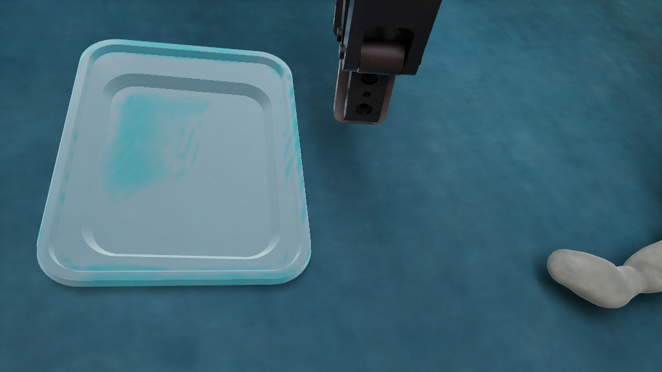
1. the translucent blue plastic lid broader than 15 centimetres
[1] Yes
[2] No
2
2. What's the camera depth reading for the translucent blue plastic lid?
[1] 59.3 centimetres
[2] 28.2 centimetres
2
